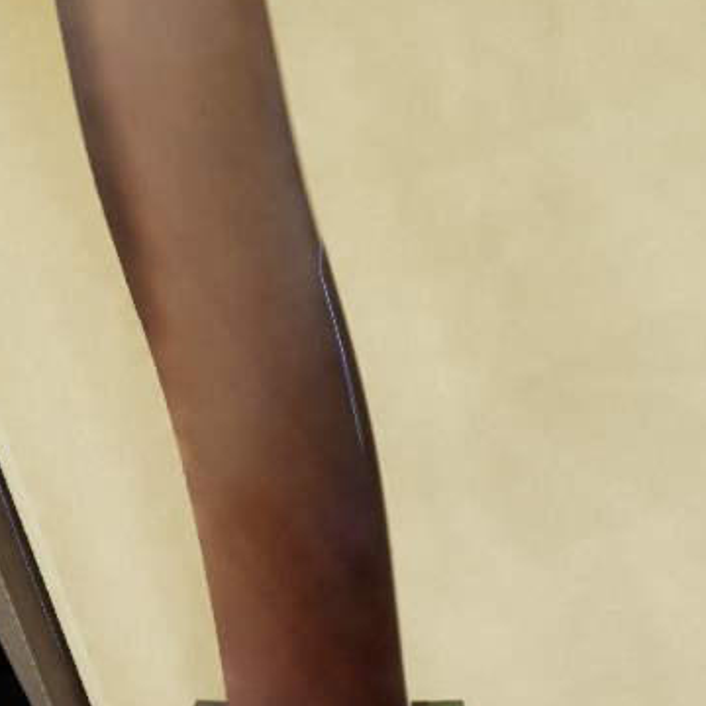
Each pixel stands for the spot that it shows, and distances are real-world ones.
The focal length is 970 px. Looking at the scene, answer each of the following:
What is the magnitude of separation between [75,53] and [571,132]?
123 mm

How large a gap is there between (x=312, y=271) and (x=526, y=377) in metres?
0.12

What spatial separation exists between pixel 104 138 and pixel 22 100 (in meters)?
0.12

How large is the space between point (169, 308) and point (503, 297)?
122 mm

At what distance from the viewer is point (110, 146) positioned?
4.17 inches

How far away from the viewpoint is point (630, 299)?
20.2 cm

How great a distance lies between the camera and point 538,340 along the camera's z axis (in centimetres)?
21.3

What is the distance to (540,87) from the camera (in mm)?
204

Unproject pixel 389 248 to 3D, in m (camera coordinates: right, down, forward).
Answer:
(0.009, -0.024, 0.226)

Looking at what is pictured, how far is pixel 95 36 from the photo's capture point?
4.18 inches

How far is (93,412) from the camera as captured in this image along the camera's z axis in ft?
0.65

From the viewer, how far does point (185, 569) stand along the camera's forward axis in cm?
20.6

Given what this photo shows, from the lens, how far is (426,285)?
223 millimetres

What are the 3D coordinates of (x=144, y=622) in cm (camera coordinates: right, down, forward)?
(-4.1, 5.4, 19.2)

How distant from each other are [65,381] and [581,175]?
0.372 feet

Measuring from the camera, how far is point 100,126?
0.348 feet

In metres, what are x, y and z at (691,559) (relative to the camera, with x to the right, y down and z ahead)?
(0.073, 0.045, 0.205)
